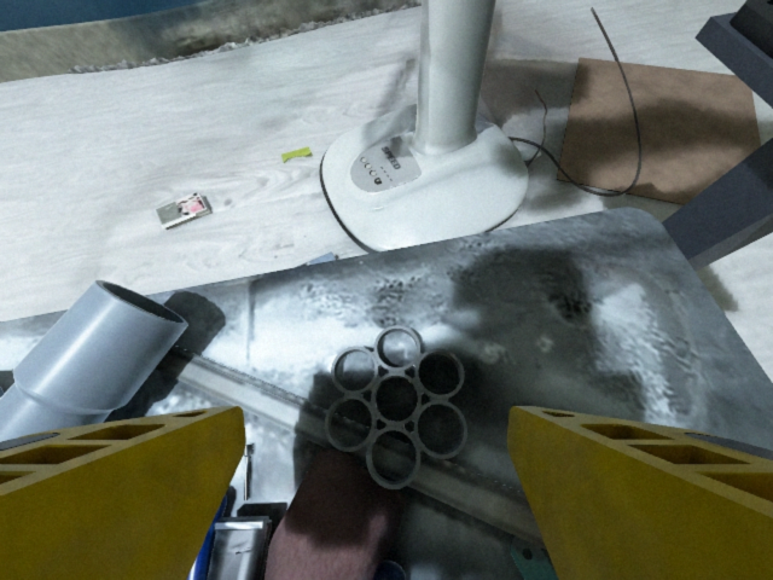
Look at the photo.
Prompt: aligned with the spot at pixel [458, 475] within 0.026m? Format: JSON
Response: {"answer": false}

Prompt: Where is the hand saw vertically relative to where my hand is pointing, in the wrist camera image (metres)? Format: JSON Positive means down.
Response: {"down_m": 0.057}

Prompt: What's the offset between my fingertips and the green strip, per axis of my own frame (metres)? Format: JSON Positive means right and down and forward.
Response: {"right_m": 0.058, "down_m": 0.065, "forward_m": 0.008}

